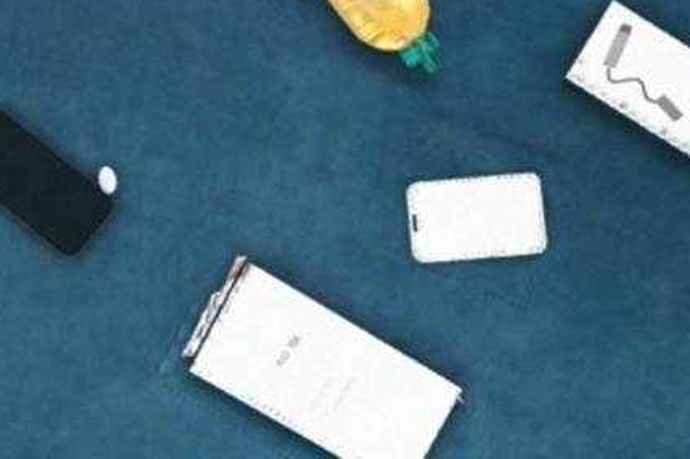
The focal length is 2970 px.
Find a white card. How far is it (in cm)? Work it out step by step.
Position in the image: (504, 206)
Edges: (473, 178), (480, 257)
Size in pixels = sqrt((480 - 473)^2 + (257 - 178)^2) = 79 px
Actual size: about 5.7 cm
Distance from the camera = focal length * actual size / size in pixels = 2970 * 5.7 / 79 = 214.3 cm
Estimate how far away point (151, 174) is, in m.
2.108
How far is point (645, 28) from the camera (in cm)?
215.2
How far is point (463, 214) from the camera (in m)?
2.126
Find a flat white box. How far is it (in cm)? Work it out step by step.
Position in the image: (366, 417)
Edges: (219, 316), (431, 442)
Size in pixels = sqrt((431 - 219)^2 + (442 - 316)^2) = 247 px
Actual size: about 17.2 cm
Distance from the camera = focal length * actual size / size in pixels = 2970 * 17.2 / 247 = 206.8 cm
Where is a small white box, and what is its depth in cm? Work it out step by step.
Position in the image: (669, 80)
Edges: (625, 124), (678, 40)
Size in pixels = sqrt((678 - 625)^2 + (124 - 40)^2) = 99 px
Actual size: about 7.2 cm
Distance from the camera = focal length * actual size / size in pixels = 2970 * 7.2 / 99 = 216.0 cm
